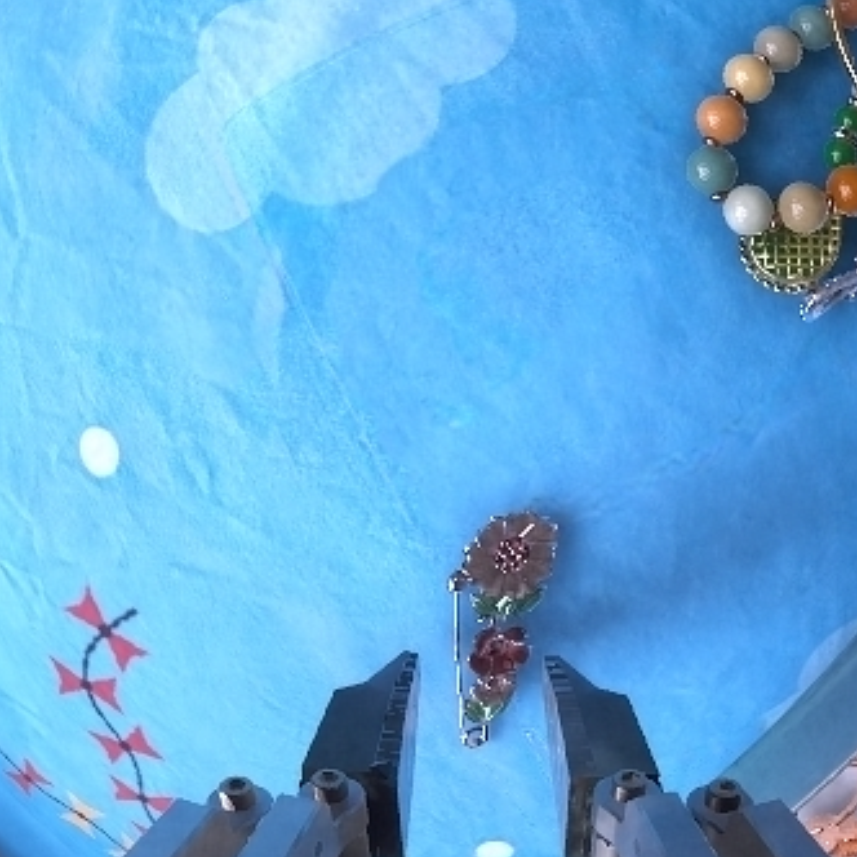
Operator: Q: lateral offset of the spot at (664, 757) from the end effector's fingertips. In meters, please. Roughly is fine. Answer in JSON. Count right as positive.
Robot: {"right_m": 0.05}
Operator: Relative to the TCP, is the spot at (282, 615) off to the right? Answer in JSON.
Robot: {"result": false}
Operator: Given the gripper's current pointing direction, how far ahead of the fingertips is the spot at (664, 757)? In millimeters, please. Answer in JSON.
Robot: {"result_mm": 17}
